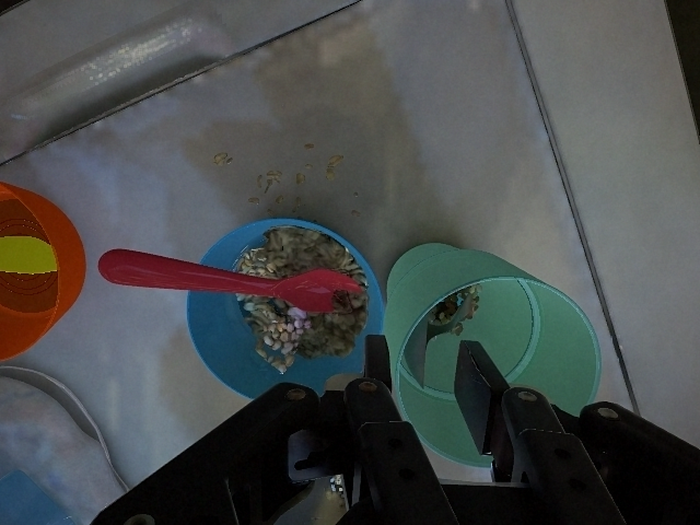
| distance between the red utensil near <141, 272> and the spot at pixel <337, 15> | 20 centimeters |
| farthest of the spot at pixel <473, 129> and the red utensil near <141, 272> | the spot at pixel <473, 129> |
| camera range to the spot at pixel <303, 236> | 31 centimeters |
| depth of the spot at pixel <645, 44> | 30 centimeters |
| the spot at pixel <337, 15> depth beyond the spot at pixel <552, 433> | 20 centimeters |
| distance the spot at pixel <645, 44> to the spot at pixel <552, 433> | 30 centimeters |
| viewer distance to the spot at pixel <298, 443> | 11 centimeters |
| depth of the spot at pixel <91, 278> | 33 centimeters |
